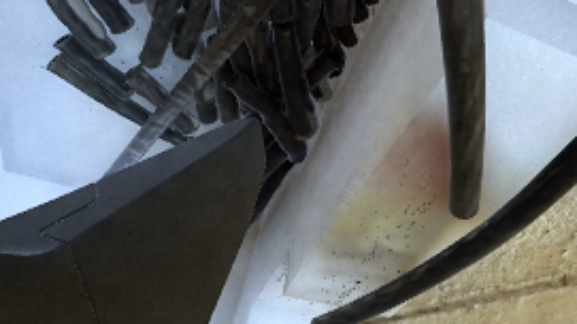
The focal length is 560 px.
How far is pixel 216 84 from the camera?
1.095 ft

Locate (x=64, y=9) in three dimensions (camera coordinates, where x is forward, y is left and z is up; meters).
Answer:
(0.302, 0.106, 0.077)

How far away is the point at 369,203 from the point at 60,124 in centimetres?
25.7

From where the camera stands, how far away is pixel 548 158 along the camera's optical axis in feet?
0.595

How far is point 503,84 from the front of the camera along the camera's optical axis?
0.158m

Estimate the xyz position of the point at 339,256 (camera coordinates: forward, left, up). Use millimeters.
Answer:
(261, -26, -42)

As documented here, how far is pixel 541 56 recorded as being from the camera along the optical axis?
0.147 m

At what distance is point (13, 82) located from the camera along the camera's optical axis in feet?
1.238

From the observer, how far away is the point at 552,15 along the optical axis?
0.151 meters

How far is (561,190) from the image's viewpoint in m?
0.175

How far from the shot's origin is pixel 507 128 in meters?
0.174

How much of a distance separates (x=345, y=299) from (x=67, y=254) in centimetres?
24.0

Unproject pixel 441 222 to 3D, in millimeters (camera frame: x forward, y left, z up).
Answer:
(225, -64, -25)

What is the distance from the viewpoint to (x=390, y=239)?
24.2 centimetres
